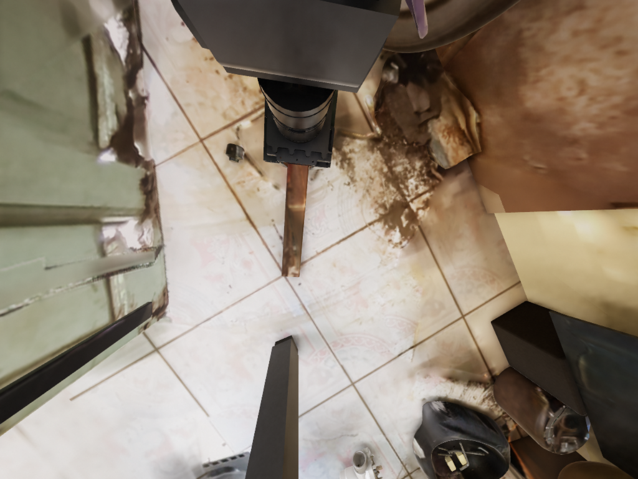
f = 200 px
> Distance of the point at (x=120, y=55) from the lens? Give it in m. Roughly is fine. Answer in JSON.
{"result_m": 0.31}
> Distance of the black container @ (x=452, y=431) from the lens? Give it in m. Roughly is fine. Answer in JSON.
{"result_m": 0.43}
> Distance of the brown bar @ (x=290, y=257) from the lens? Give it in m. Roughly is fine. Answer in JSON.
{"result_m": 0.38}
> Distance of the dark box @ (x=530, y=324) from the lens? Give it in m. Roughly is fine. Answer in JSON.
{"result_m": 0.42}
